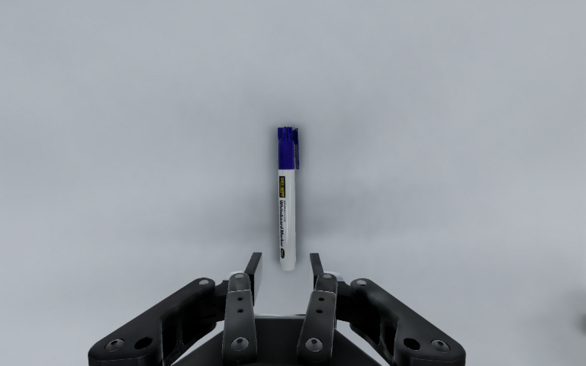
closest to fingertips between the spot at x=126, y=123 and the white marker at x=289, y=251: The white marker at x=289, y=251.
lateral move to align with the spot at x=126, y=303: Left: 160 millimetres.
the spot at x=400, y=134 position wrt fingertips: Right: 106 millimetres; up: 105 millimetres; forward: 47 millimetres.
fingertip approach distance the spot at x=126, y=303: 44 millimetres.
